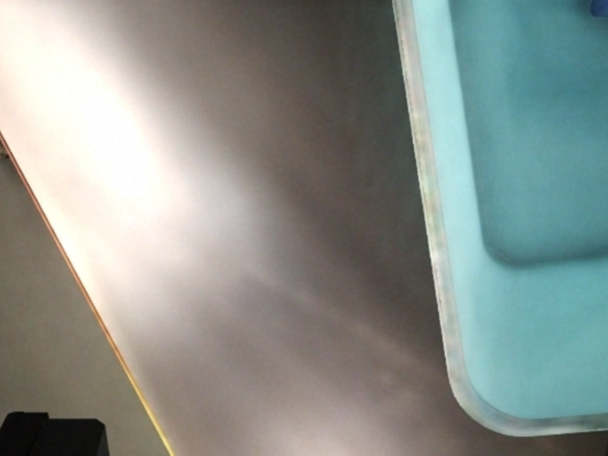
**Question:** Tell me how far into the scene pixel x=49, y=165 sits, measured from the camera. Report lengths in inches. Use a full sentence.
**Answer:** The scene depth at pixel x=49, y=165 is 11.0in.

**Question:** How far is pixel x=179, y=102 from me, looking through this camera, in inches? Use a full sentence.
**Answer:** From where the picture was taken, pixel x=179, y=102 is about 10.5in away.

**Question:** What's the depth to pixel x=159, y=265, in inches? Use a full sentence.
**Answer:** Judging by eye, pixel x=159, y=265 is 11.0in from the camera.

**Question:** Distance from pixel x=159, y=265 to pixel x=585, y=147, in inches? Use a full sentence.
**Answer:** The segment joining pixel x=585, y=147 and pixel x=159, y=265 has a length of 5.7in.

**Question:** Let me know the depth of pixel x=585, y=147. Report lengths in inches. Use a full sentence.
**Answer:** The photo places pixel x=585, y=147 at a depth of 9.5in.

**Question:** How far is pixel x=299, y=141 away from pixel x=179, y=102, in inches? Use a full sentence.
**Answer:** The 3D distance between pixel x=299, y=141 and pixel x=179, y=102 comes to 1.7in.

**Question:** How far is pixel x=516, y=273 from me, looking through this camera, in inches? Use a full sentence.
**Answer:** From the lens, pixel x=516, y=273 is about 9.7in away.

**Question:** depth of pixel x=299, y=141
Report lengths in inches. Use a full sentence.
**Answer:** The photo places pixel x=299, y=141 at a depth of 10.3in.

